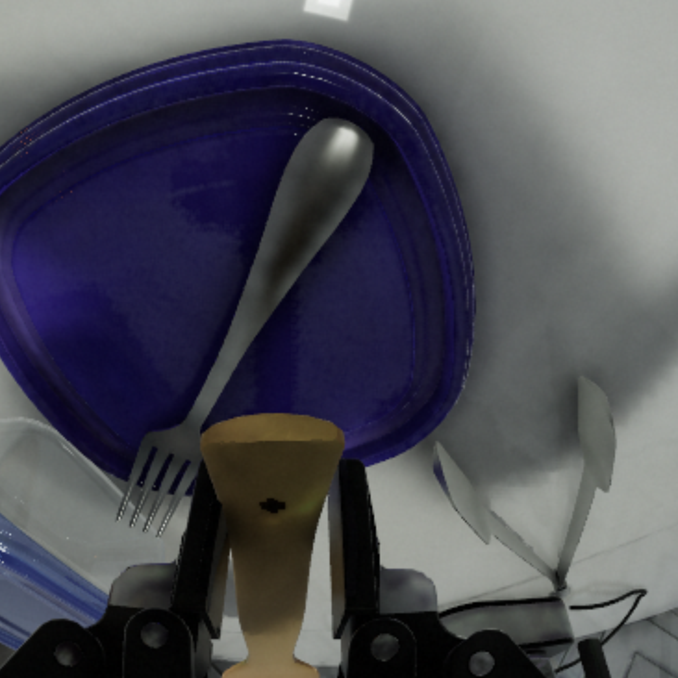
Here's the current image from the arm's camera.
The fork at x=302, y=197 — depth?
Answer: about 129 millimetres
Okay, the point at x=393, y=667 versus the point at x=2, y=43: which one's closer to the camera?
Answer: the point at x=393, y=667
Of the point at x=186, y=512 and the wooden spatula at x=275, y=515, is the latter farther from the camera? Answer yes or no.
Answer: no
